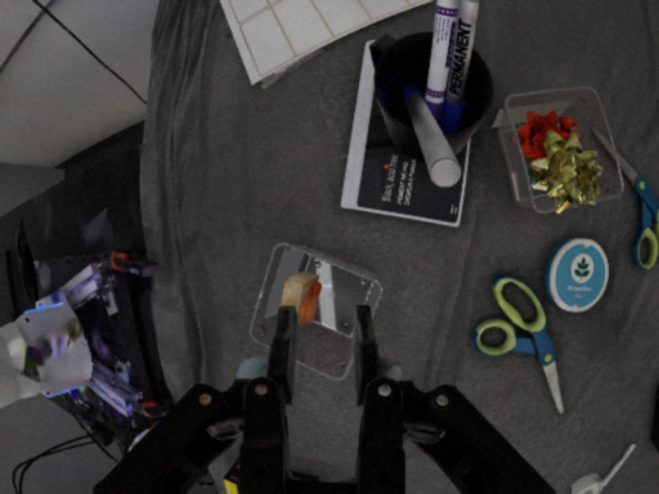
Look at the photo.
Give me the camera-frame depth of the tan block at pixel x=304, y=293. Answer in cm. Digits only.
29.6

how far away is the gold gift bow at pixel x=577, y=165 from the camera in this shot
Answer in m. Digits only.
0.177

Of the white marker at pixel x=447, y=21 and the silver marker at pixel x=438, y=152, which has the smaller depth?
silver marker

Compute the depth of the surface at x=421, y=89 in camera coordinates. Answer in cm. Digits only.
24.7

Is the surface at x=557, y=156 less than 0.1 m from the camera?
no

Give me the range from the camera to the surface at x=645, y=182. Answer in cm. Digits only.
21.9

